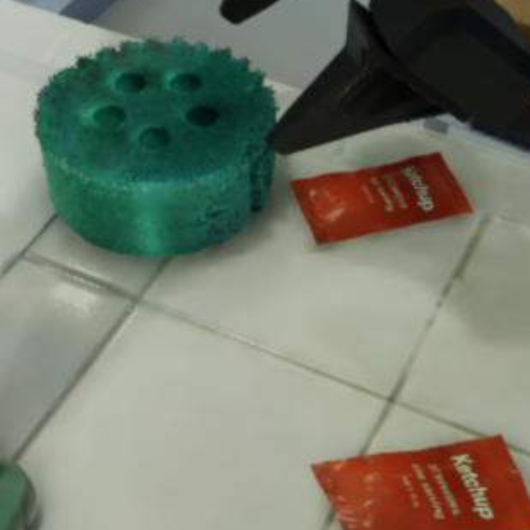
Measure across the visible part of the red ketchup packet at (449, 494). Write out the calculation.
Physical size ≈ 6.6 cm
Edges: (334, 512), (522, 483)
Size in pixels = √((522 − 334)² + (512 − 483)²) = 190 px
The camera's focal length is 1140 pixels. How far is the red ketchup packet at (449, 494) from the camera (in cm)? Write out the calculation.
Depth = focal length × physical size ÷ size in pixels = 1140 × 6.6 ÷ 190 = 39.6 cm
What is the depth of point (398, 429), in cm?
41.4
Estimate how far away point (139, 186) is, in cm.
44.4
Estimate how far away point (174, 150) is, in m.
0.463
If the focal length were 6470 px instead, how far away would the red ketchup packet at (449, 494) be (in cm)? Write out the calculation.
Depth = focal length × physical size ÷ size in pixels = 6470 × 6.6 ÷ 190 = 224.7 cm
